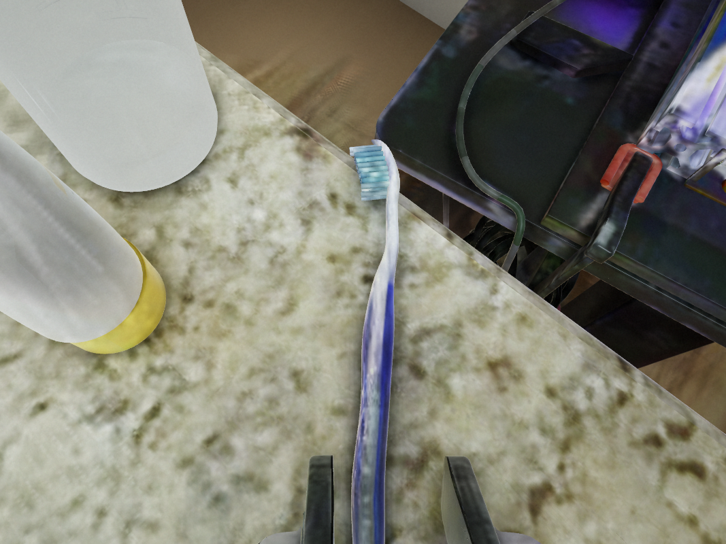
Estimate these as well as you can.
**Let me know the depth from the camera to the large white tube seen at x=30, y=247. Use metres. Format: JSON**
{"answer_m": 0.102}

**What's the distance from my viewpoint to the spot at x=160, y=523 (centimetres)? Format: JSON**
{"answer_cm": 15.6}

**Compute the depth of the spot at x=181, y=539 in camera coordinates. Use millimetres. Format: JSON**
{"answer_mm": 155}

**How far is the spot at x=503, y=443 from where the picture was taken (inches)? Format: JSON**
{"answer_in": 6.7}

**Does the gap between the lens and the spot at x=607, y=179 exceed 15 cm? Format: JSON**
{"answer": true}

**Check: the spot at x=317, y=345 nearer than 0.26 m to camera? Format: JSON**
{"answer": true}

